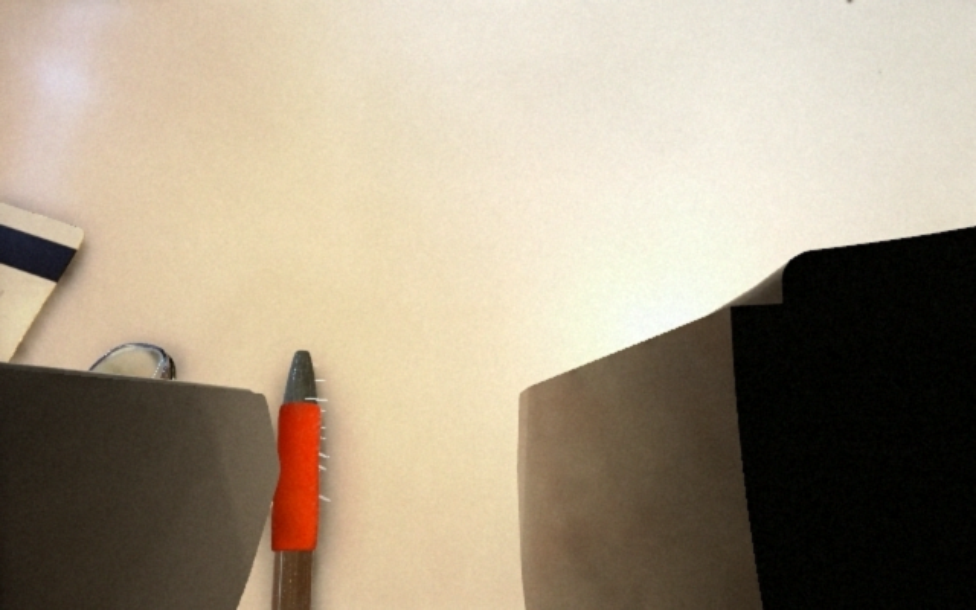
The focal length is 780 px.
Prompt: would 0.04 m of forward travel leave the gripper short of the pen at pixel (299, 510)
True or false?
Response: True.

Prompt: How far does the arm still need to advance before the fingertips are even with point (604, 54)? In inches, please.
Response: 7.3 in.

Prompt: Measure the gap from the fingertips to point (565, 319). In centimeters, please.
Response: 13.8 cm.

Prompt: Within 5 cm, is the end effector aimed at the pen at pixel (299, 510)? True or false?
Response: False.

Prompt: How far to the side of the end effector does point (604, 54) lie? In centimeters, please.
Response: Right 4.7 cm.

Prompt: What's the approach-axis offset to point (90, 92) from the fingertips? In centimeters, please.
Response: 20.1 cm.

